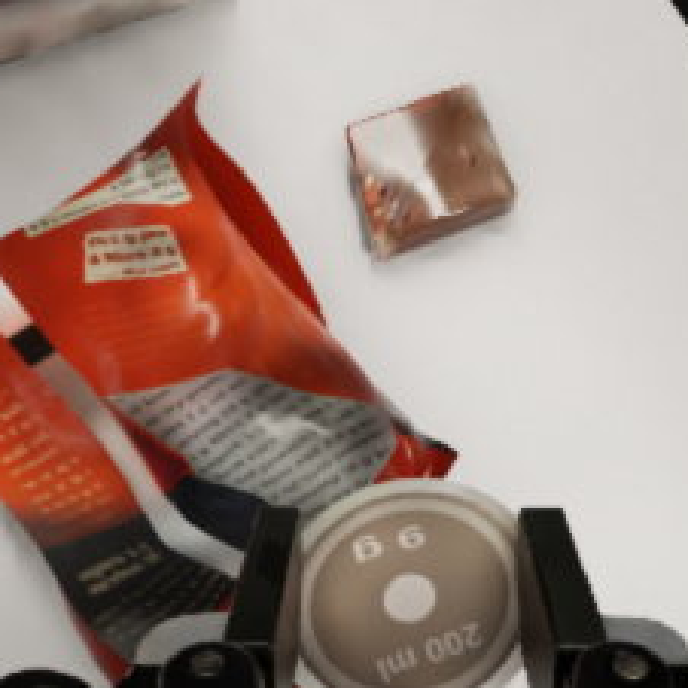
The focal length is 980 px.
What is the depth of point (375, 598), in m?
0.16
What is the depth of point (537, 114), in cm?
34.3
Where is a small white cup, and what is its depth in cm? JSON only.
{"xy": [424, 567], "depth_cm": 16.6}
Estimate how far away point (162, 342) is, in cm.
24.2
